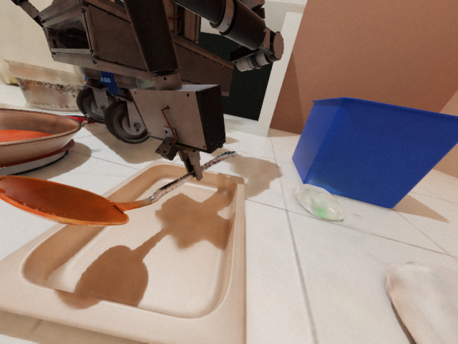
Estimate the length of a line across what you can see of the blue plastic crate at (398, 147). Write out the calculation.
Physical size: about 31.6 cm
Edges: (365, 202), (383, 103)
Size in pixels = sqrt((383 - 365)^2 + (202 - 103)^2) = 101 px
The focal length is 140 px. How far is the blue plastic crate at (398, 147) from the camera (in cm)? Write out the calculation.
Depth = focal length * physical size / size in pixels = 140 * 31.6 / 101 = 43.8 cm
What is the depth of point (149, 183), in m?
0.37
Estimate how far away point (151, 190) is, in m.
0.36
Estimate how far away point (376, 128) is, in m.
0.40
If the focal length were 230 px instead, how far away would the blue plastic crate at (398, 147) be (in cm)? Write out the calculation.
Depth = focal length * physical size / size in pixels = 230 * 31.6 / 101 = 72.0 cm
